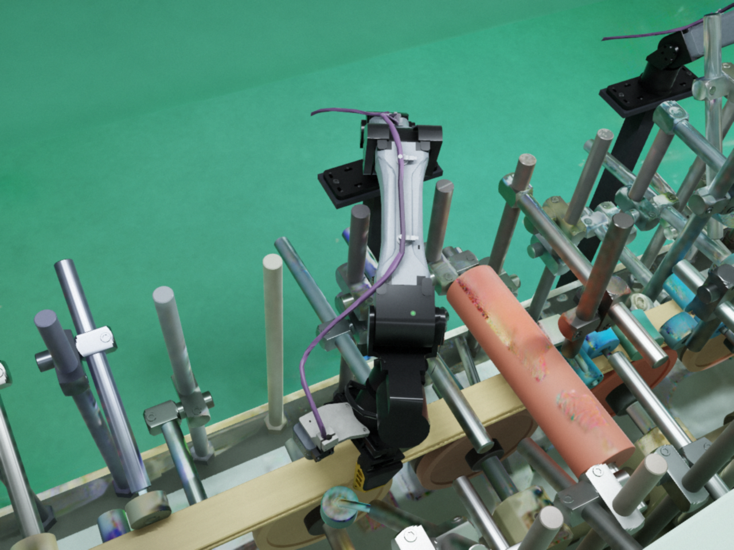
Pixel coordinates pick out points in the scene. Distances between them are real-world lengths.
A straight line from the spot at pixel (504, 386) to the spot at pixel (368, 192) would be 434 mm long.
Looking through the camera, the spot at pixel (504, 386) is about 1083 mm away.
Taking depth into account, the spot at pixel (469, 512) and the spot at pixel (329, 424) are 256 mm apart.
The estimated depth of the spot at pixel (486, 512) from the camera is 1014 mm.
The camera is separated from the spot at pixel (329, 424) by 911 mm.
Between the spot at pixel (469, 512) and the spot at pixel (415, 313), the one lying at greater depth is the spot at pixel (469, 512).
